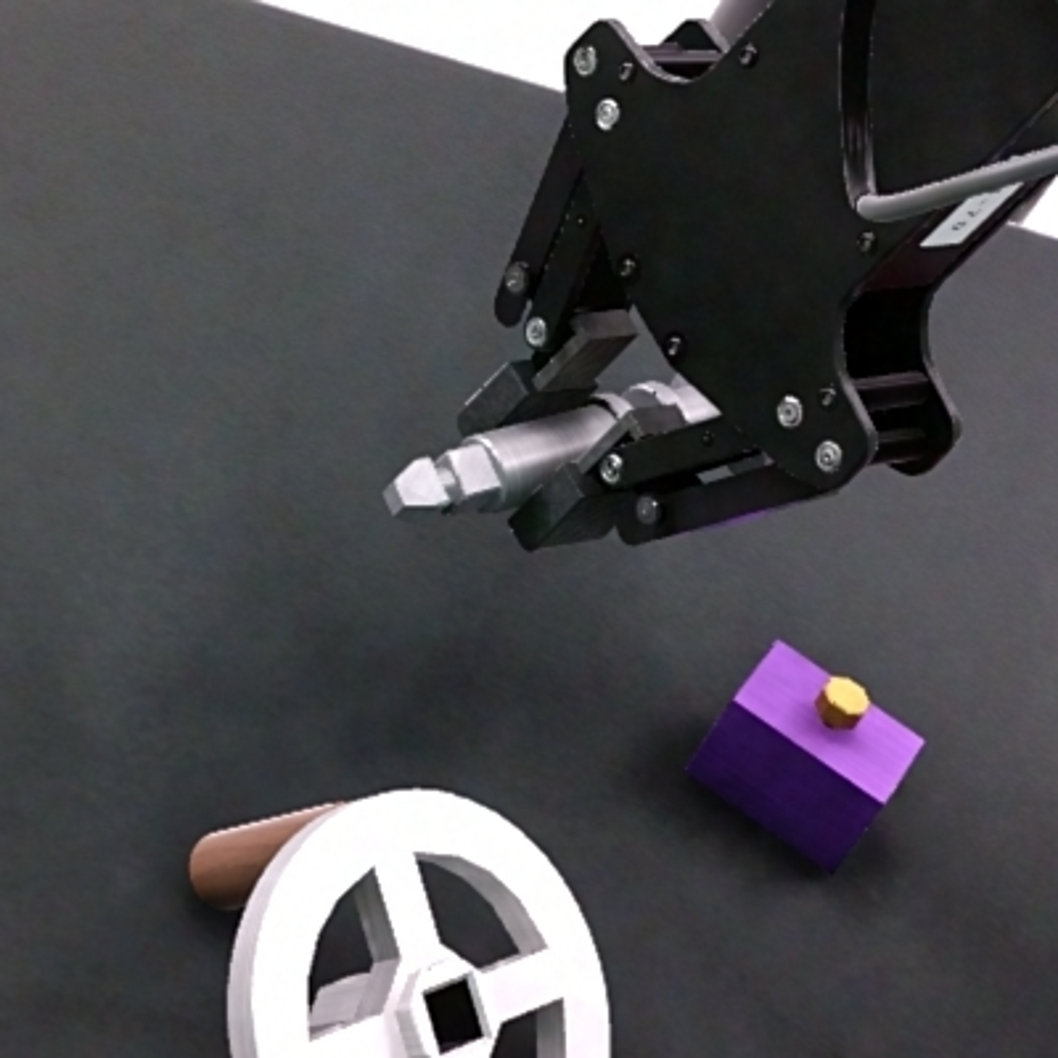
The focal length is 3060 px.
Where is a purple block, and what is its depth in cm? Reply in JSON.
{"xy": [823, 755], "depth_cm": 56.5}
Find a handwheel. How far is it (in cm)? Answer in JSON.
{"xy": [387, 1032], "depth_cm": 46.8}
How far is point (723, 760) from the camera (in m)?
0.574
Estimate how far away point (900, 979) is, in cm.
56.3
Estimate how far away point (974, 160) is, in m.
0.449
